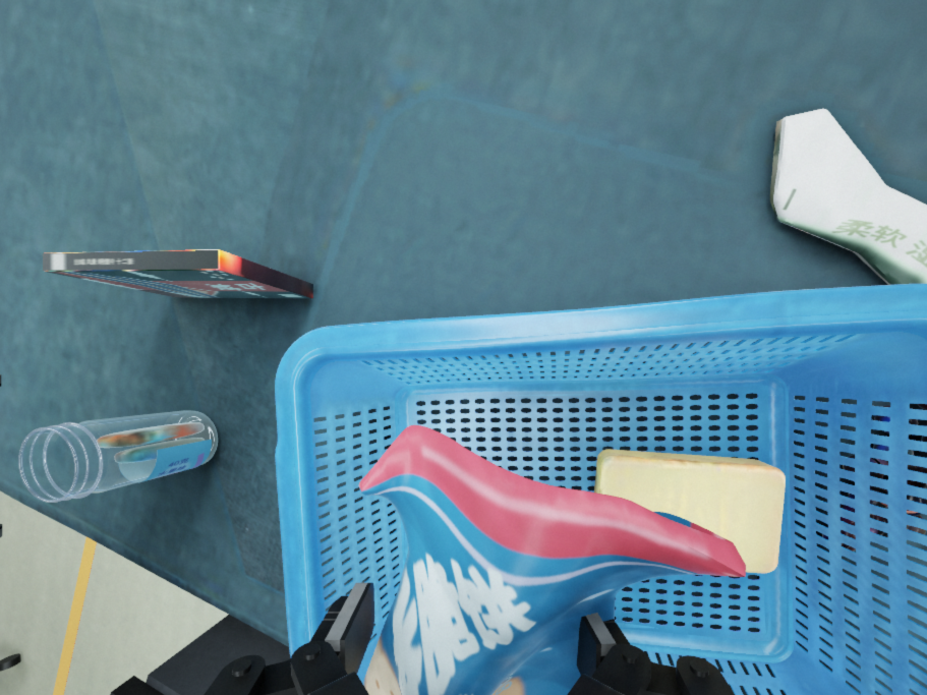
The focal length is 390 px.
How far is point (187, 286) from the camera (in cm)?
29.8
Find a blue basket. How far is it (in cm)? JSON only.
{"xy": [883, 323], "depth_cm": 16.7}
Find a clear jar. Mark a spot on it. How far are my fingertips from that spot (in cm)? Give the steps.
Where the fingertips would meet: pixel (469, 597), depth ≈ 17.1 cm
Clear jar: pixel (120, 451), depth ≈ 27.3 cm
Forward = object depth − fingertip depth = 27.3 − 17.1 = 10.2 cm
Right of the fingertips ≈ -24.5 cm
Down from the fingertips ≈ -4.8 cm
Distance = √(forward² + right² + down²) = √(10.2² + (-24.5)² + (-4.8)²) = 27.0 cm
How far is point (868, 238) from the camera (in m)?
0.235
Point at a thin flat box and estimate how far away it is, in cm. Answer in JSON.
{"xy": [152, 278], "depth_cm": 27.3}
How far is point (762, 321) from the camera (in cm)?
17.5
